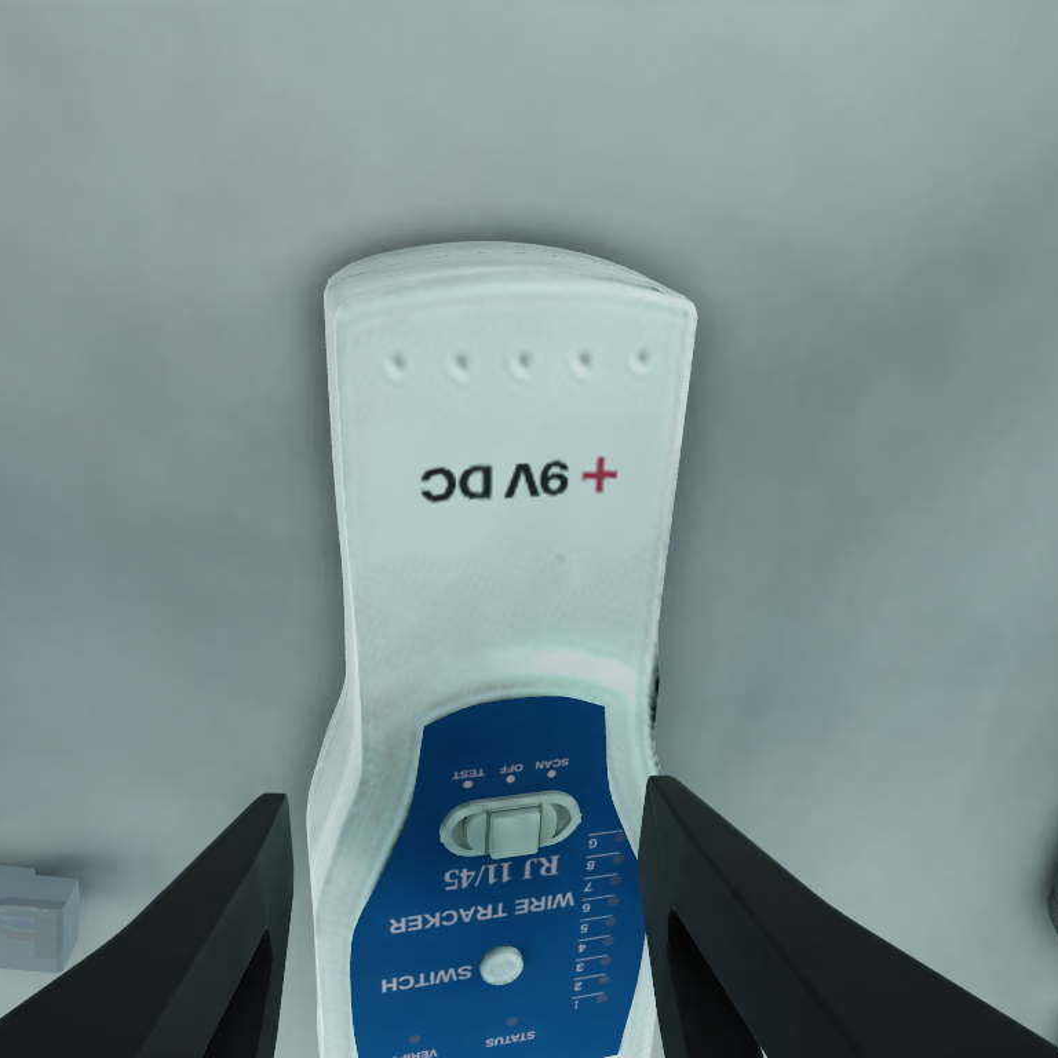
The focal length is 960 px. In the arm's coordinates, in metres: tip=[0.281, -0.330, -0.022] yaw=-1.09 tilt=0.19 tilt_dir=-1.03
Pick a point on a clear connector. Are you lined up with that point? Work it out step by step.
Clear connector: at (21, 925)
Going straight down, the gripper lands at: (450, 775)
Error right in the picture: about -0.058 m
Error up in the picture: about -0.031 m
Picture right, in the arm's axes = (cos(yaw), sin(yaw)) = (cos(-1.09), sin(-1.09)) = (0.462, -0.887)
Picture up, in the arm's axes = (-sin(yaw), cos(yaw)) = (0.887, 0.462)
Move = error right * picture right + error up * picture up = -0.058 * (0.462, -0.887) + (-0.031) * (0.887, 0.462) = (-0.054, 0.037) m
New position = tip + move = (0.281, -0.330) + (-0.054, 0.037) = (0.227, -0.293) m
Distance to move = sqrt((-0.054)^2 + 0.037^2) = 0.065 m
Lined up (within 0.02 m)? 0.065 >= 0.02, so no
